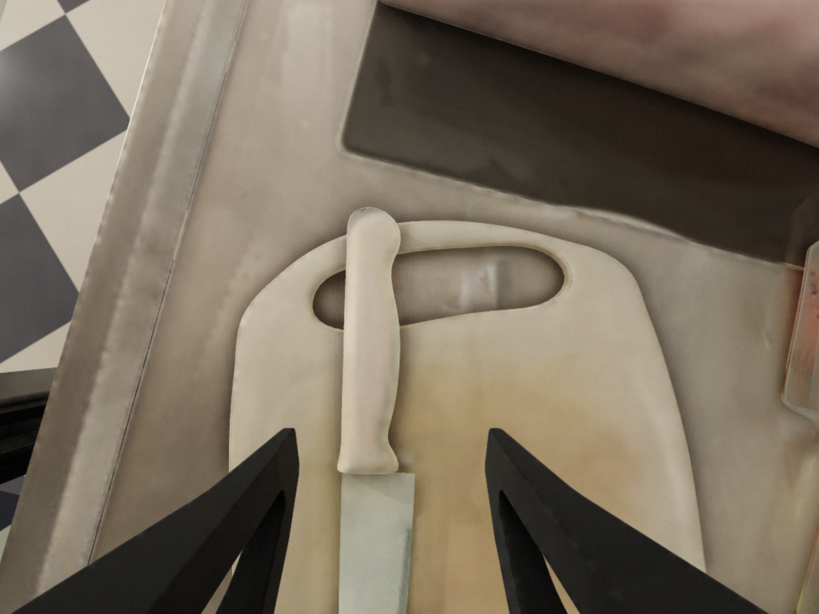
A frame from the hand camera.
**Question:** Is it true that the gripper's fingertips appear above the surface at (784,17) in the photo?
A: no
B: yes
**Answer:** A

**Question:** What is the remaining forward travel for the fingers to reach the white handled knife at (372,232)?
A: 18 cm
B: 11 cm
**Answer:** B

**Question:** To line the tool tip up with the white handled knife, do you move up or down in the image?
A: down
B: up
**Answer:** B

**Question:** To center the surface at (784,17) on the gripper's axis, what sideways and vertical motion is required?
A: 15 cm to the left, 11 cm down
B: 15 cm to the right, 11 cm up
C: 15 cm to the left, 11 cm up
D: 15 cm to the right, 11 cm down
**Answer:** B

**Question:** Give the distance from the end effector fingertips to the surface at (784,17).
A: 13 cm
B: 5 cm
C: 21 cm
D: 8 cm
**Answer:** C

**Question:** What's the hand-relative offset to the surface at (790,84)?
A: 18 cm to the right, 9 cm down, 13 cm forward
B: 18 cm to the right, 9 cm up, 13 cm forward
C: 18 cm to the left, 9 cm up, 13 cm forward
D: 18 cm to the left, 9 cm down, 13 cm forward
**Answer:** B

